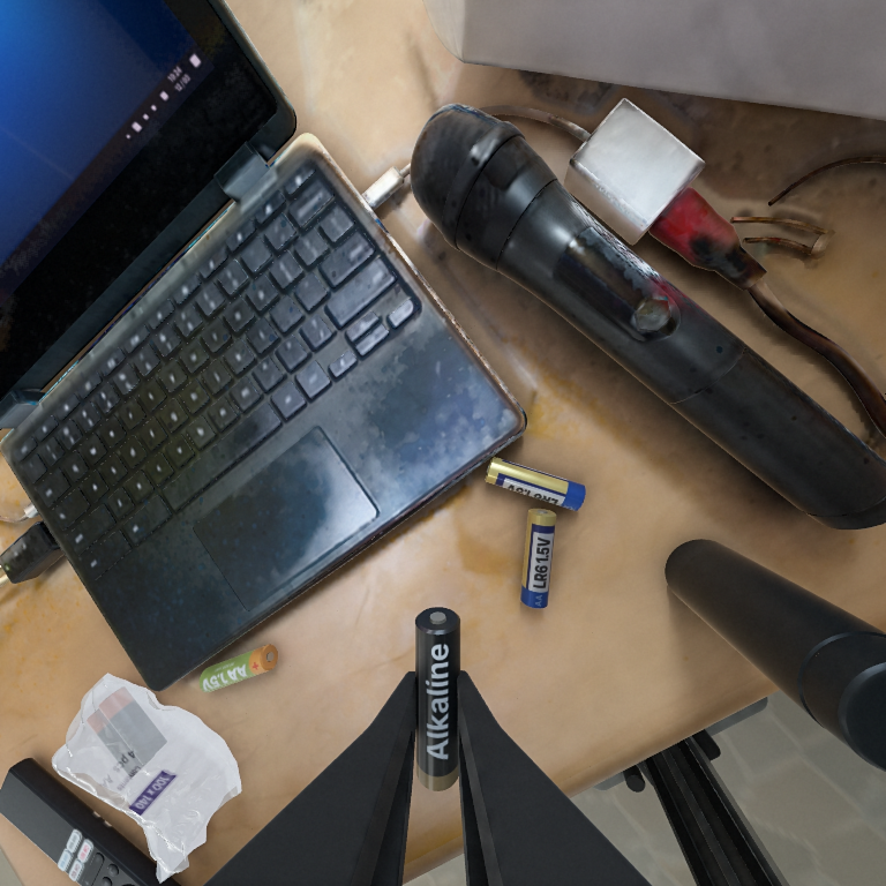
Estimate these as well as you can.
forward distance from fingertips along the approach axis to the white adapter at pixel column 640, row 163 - 0.06 m
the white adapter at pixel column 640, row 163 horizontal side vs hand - right
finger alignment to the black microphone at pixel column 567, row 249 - right by 0.05 m and up by 0.16 m
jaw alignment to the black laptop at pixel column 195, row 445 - left by 0.15 m and up by 0.07 m
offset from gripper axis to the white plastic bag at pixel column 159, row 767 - left by 0.18 m and down by 0.14 m
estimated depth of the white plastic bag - 0.21 m
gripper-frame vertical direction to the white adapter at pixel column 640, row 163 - up
